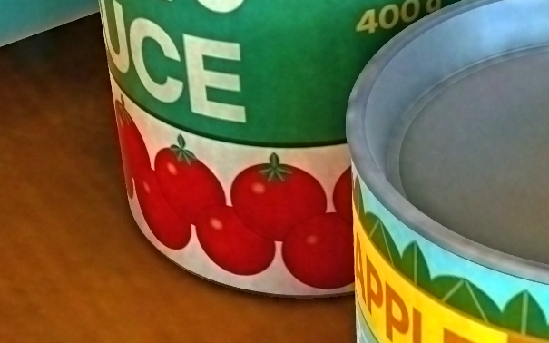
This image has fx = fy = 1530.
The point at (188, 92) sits 231 millimetres from the camera.
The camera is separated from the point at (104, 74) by 308 millimetres.
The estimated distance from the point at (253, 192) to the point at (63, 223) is 47 millimetres.
